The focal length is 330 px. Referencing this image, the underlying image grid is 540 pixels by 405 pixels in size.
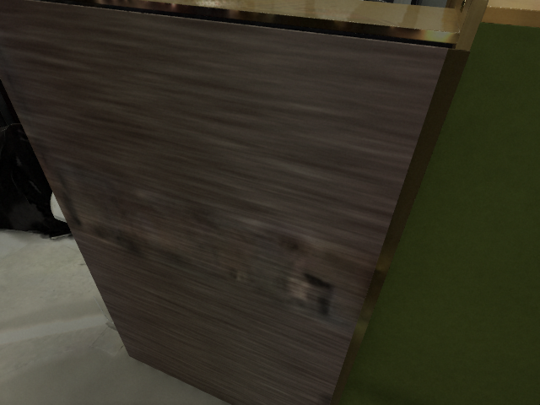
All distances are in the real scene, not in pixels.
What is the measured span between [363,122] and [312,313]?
0.35 meters

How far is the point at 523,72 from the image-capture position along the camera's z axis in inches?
10.83

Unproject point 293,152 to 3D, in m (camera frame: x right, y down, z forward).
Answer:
(0.027, -0.059, 0.395)

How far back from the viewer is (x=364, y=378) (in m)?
0.62

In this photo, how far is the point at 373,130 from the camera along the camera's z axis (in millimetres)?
343

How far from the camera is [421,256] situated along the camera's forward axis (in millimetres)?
418

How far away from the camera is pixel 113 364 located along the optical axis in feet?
3.38

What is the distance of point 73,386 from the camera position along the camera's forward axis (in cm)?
97.8

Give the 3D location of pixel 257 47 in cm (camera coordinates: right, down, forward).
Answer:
(-1.2, -15.8, 34.0)

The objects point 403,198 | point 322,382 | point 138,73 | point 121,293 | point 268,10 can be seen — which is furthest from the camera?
point 121,293

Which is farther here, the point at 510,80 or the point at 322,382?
the point at 322,382

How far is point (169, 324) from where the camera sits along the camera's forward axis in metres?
0.80

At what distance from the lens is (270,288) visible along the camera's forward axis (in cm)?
56.7

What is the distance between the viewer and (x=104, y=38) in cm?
40.5

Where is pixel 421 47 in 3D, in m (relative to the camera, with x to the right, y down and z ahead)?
(0.130, -0.133, 0.287)

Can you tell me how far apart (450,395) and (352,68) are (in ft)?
1.82

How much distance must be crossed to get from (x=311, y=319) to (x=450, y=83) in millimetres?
420

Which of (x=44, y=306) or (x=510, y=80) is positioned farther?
(x=44, y=306)

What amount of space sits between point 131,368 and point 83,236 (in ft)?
1.75

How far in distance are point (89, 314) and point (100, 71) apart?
100.6cm

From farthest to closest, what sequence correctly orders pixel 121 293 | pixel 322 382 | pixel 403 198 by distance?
pixel 121 293 → pixel 322 382 → pixel 403 198

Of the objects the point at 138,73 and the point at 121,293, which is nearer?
the point at 138,73

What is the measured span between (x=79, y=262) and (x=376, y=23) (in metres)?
1.41
